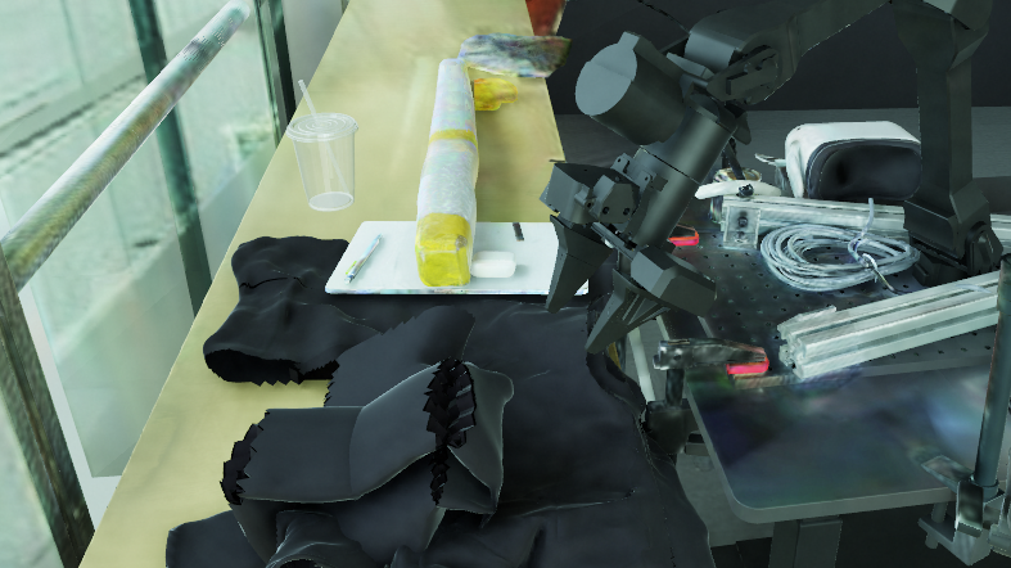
Question: Would the clear plastic cup at pixel column 316, row 171 go between two walls 0.09m apart?
A: No
B: Yes
Answer: B

Question: I need the actual distance from the grey plastic bag at pixel column 496, row 46 to the clear plastic cup at pixel column 316, row 171, not the on-screen one.
A: 0.809m
B: 2.494m
C: 0.460m
D: 1.420m
Answer: A

Question: Looking at this photo, what's the depth of the long wrapped package at pixel column 448, row 203?
A: 8.358m
B: 2.197m
C: 4.285m
D: 1.126m
Answer: D

Question: What distance is the grey plastic bag at pixel column 496, row 46 from the camera at?
A: 13.527m
B: 7.122m
C: 3.750m
D: 1.974m
Answer: D

Question: Range to the black garment at pixel column 429, row 510?
A: 1.415m
B: 0.667m
C: 0.314m
Answer: B

Question: Camera-to-clear plastic cup at pixel column 316, row 171 range?
A: 2.682m
B: 1.830m
C: 1.249m
Answer: C

Question: Next, the distance between the grey cable coil at pixel column 849, row 280 and the long wrapped package at pixel column 448, row 203.
A: 0.483m
B: 0.977m
Answer: A

